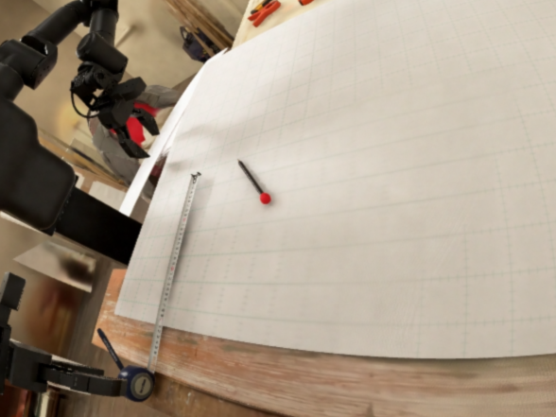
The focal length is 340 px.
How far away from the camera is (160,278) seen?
0.605 m

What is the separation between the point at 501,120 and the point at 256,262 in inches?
15.56

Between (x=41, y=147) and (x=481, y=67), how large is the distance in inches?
34.91

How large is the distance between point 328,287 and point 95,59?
2.311ft

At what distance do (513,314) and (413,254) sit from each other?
133mm

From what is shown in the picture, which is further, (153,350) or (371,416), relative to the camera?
(153,350)

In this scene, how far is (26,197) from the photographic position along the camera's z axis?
606 mm

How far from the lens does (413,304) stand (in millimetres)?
330

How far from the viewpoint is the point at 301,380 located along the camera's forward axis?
364mm

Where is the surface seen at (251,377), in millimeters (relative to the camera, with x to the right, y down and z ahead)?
(-32, 222, 401)

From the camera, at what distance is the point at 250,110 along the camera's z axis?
2.295ft

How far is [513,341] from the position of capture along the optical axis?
9.85 inches

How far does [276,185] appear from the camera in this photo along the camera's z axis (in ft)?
1.779

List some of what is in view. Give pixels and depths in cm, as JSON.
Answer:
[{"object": "blue tape measure", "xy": [137, 390], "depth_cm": 45.4}]

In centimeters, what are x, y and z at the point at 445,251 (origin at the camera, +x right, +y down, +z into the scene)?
(18.5, 4.6, 33.6)

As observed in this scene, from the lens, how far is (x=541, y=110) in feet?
1.065

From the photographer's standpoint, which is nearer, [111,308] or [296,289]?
[296,289]

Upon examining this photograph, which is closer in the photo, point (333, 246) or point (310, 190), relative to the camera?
point (333, 246)
